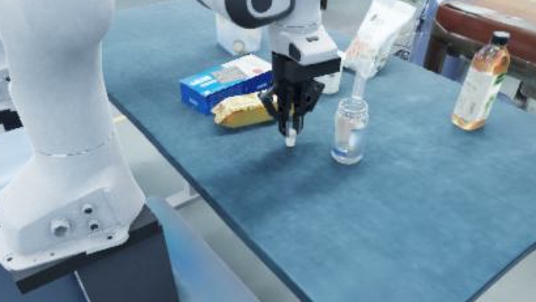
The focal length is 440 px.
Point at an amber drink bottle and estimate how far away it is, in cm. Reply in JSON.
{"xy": [481, 90], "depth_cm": 85.3}
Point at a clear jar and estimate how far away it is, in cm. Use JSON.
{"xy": [345, 145], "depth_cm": 78.7}
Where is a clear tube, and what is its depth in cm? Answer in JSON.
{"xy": [362, 79], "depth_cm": 74.6}
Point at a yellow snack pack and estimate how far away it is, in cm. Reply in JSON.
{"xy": [230, 117], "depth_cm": 88.8}
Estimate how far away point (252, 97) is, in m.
0.917
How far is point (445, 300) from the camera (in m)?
0.588
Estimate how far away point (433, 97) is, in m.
1.026
